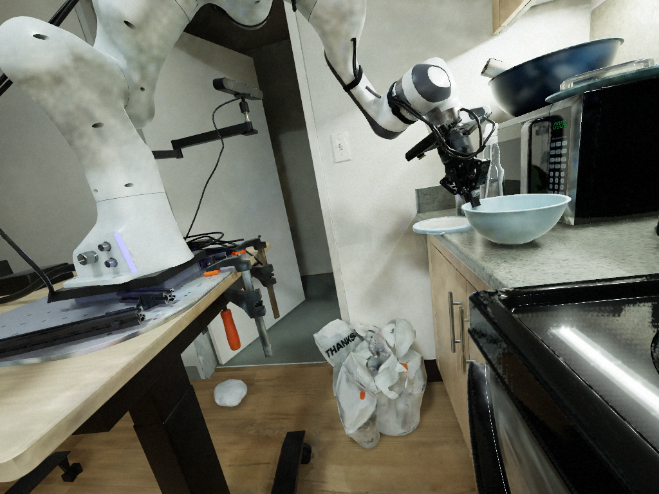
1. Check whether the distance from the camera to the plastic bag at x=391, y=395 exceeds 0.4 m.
yes
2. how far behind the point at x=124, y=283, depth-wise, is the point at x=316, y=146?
approx. 0.623 m
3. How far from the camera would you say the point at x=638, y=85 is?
approx. 0.498 m
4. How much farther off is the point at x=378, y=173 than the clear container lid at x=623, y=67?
approx. 0.604 m
